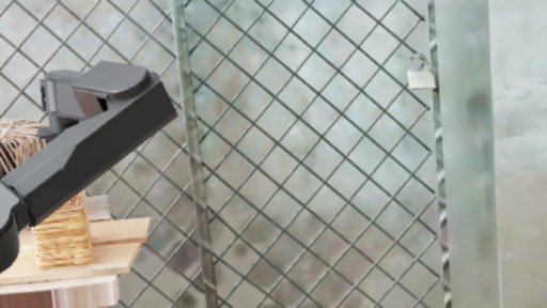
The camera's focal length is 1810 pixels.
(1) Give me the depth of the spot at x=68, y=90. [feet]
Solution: 10.6
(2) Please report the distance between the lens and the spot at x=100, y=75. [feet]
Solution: 10.3
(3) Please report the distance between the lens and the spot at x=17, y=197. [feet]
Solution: 9.6
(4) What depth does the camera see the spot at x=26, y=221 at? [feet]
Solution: 9.8
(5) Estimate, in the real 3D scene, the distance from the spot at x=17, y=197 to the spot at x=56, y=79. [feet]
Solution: 1.3
